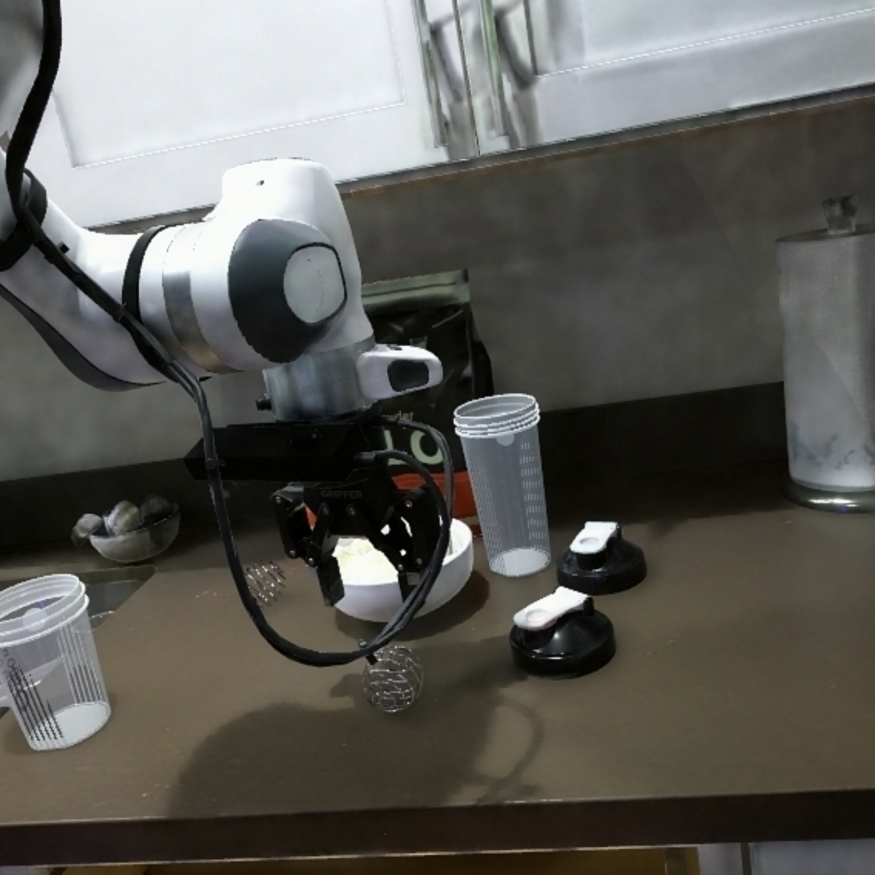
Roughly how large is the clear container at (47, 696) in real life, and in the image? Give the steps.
Actual size ≈ 15.6 cm
Edge pixels: (19, 583), (77, 742)
Apparent size = √((77 − 19)² + (742 − 583)²) = 169 px
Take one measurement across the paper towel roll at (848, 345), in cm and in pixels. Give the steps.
Actual size ≈ 28.6 cm
Edge pixels: (842, 233), (858, 492)
Apparent size = √((858 − 842)² + (492 − 233)²) = 259 px
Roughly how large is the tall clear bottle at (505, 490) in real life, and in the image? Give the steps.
Actual size ≈ 20.2 cm
Edge pixels: (493, 396), (516, 576)
Apparent size = √((516 − 493)² + (576 − 396)²) = 181 px
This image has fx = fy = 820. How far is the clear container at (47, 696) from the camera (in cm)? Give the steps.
Distance = focal length × actual size / apparent size = 820 × 15.6 / 169 = 75.7 cm
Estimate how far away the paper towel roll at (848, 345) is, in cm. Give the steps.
Distance = focal length × actual size / apparent size = 820 × 28.6 / 259 = 90.5 cm
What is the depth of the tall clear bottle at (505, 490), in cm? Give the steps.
Distance = focal length × actual size / apparent size = 820 × 20.2 / 181 = 91.5 cm
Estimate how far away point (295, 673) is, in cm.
78.2
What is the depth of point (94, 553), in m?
1.208
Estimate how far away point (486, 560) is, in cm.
95.2
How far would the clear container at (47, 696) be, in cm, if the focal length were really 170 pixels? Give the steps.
Distance = focal length × actual size / apparent size = 170 × 15.6 / 169 = 15.7 cm
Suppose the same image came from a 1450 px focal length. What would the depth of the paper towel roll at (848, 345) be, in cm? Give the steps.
Distance = focal length × actual size / apparent size = 1450 × 28.6 / 259 = 160.1 cm
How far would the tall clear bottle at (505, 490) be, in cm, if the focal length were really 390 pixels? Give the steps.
Distance = focal length × actual size / apparent size = 390 × 20.2 / 181 = 43.5 cm
